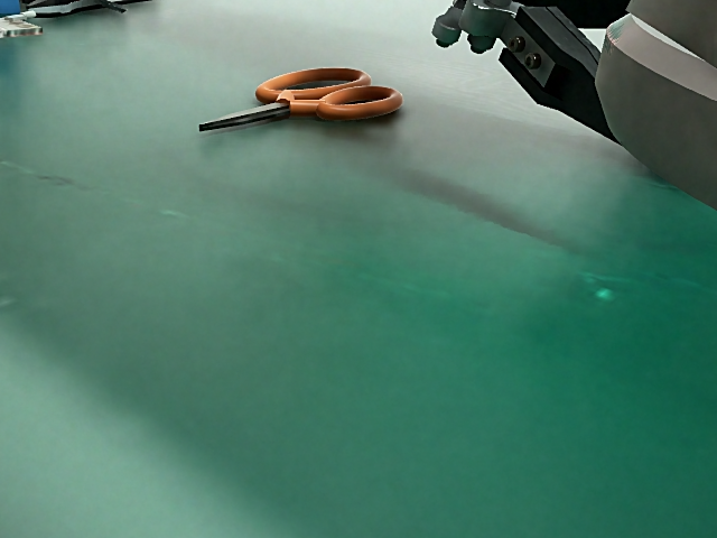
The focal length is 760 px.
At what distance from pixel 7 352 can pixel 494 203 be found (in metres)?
0.174

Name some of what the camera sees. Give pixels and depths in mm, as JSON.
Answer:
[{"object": "orange handled scissors", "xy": [361, 90], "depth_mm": 390}]

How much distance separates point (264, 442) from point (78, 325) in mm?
63

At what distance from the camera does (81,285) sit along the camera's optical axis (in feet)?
0.665

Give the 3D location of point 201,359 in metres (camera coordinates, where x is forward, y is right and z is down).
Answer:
(0.176, -0.037, 0.021)

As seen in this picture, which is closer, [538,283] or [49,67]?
[538,283]

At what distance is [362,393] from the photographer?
0.556 feet

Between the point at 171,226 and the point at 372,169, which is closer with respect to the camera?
the point at 171,226

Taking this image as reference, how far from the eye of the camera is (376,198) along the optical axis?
27.5cm

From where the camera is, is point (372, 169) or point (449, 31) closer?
point (449, 31)

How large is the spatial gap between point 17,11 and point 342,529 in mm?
519

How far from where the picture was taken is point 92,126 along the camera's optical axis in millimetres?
324

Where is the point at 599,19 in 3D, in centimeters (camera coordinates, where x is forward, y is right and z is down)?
(30.7, 9.8, -10.1)

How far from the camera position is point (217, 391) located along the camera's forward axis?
0.545ft

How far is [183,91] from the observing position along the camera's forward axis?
38.5 cm

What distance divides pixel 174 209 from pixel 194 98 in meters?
0.140

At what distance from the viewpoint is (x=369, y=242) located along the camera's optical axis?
241 millimetres

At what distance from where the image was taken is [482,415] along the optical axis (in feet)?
0.544
